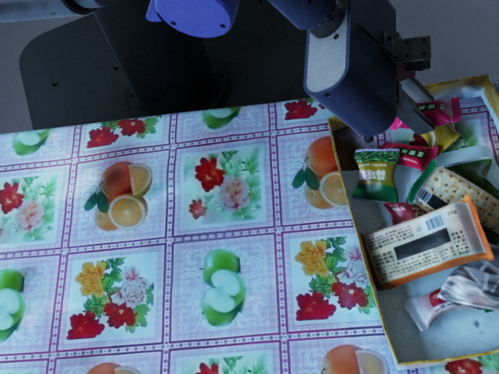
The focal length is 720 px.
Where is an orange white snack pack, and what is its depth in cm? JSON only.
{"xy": [411, 252], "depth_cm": 72.0}
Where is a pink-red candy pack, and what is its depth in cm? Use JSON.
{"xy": [447, 114], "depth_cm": 74.7}
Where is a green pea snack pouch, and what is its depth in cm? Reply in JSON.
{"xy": [372, 180], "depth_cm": 79.1}
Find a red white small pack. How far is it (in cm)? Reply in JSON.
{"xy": [421, 311], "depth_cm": 71.4}
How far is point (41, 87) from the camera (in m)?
1.444
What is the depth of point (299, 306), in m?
0.754
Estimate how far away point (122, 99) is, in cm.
139.3
